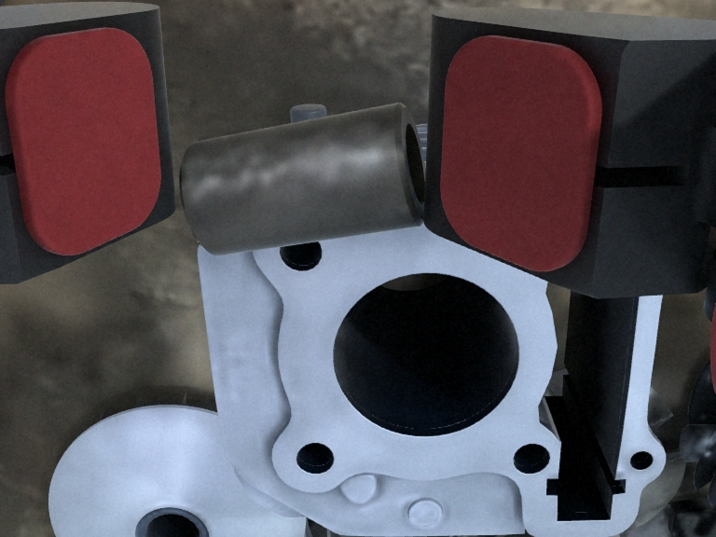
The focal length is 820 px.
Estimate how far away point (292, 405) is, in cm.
22.9
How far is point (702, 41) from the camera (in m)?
0.110
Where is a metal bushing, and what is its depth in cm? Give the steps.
Location: (271, 164)
Opposite edges: (182, 207), (423, 161)
Span in pixels = sqrt((423 - 182)^2 + (207 - 161)^2) = 245 px
True span ≈ 4.8 cm
Depth = focal length * true span / span in pixels = 820 * 4.8 / 245 = 16.1 cm
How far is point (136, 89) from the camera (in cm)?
13.8
